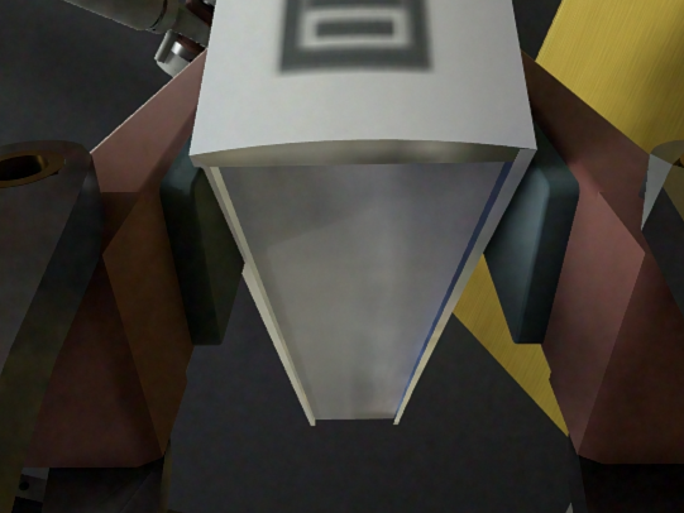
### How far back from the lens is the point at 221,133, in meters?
That's 0.051 meters.

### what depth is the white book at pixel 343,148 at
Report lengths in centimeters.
It's 5.0 centimeters away.

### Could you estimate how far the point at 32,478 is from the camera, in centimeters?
Around 41.1 centimeters.

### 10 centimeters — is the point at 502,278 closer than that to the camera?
yes

